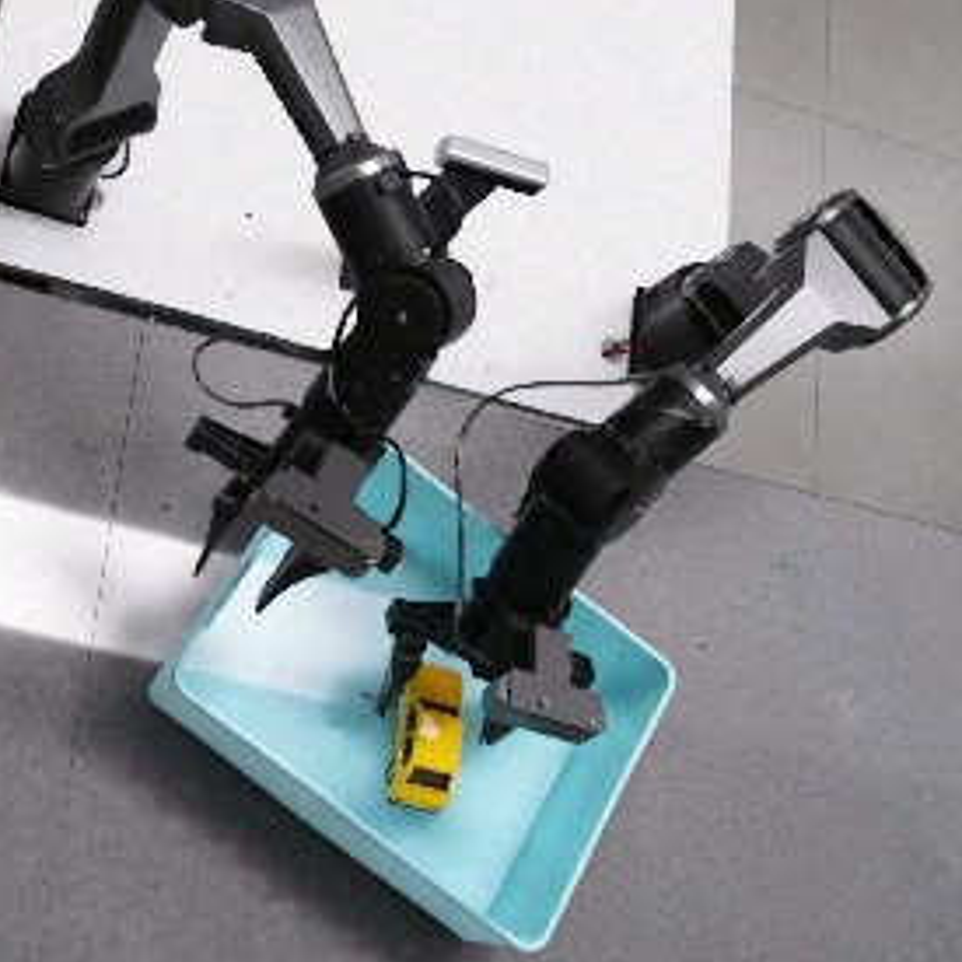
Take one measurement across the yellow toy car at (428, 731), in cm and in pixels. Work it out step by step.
True size ≈ 10.7 cm
Endpoints: (415, 807), (440, 664)
Size in pixels = √((440 − 415)² + (807 − 664)²) = 145 px
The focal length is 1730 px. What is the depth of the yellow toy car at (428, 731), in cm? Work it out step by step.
Depth = focal length × true size / size in pixels = 1730 × 10.7 / 145 = 127.7 cm
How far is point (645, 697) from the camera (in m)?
1.28
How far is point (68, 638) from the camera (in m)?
1.24
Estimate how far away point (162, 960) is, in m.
1.19
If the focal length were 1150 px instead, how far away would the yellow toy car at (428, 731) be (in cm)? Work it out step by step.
Depth = focal length × true size / size in pixels = 1150 × 10.7 / 145 = 84.9 cm
